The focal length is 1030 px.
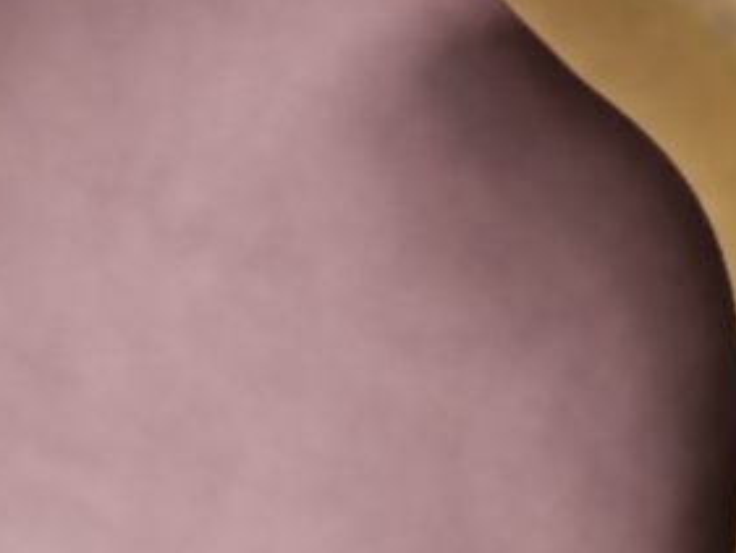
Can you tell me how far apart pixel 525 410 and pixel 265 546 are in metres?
0.056

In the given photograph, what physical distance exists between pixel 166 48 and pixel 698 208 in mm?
110

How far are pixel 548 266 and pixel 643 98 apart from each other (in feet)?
0.116

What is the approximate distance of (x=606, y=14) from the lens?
0.614 feet

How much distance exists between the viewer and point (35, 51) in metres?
0.206

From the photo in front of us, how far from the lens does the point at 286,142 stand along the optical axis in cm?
20.7

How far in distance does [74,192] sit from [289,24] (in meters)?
0.054

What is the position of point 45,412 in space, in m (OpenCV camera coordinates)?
(-0.061, 0.026, 0.192)

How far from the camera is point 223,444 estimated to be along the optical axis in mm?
194

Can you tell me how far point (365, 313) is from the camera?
0.202 m

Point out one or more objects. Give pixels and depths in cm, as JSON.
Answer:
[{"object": "yellow banana", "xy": [700, 40], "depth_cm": 18.2}]

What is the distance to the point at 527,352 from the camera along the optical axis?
7.97 inches

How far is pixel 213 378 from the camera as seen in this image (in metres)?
0.196

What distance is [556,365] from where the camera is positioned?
0.202 meters

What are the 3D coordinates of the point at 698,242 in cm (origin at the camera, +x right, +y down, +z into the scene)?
(6.5, -0.6, 21.0)
